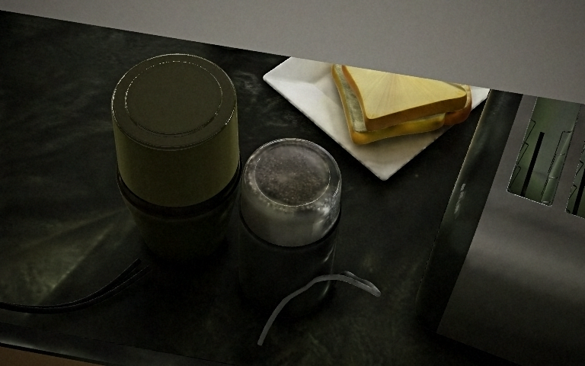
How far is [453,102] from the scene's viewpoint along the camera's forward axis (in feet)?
3.207

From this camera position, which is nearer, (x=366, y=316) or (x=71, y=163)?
(x=366, y=316)

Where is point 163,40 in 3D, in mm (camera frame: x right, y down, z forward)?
(-146, -161, 1077)

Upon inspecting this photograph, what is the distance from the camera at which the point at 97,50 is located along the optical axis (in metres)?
1.064

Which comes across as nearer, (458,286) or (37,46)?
(458,286)

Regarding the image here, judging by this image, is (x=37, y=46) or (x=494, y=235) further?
(x=37, y=46)

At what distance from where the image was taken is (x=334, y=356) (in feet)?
2.870

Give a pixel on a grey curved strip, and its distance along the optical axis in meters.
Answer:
(369, 288), 0.809 meters

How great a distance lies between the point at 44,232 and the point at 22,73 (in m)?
0.207

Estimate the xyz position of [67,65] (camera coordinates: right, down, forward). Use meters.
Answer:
(-0.248, -0.129, 1.050)

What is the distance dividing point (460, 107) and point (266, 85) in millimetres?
213

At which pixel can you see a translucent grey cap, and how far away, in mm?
(305,205), 758 mm

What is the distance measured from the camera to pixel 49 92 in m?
1.028

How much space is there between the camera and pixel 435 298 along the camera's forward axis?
32.66 inches

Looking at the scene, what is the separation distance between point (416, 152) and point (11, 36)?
1.540 feet

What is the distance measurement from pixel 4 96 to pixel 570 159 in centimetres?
59.4

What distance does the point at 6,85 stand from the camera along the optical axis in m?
1.031

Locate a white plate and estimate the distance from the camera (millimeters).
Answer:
(385,158), 982 millimeters

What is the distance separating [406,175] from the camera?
98.9 cm

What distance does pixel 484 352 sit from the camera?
0.883 m
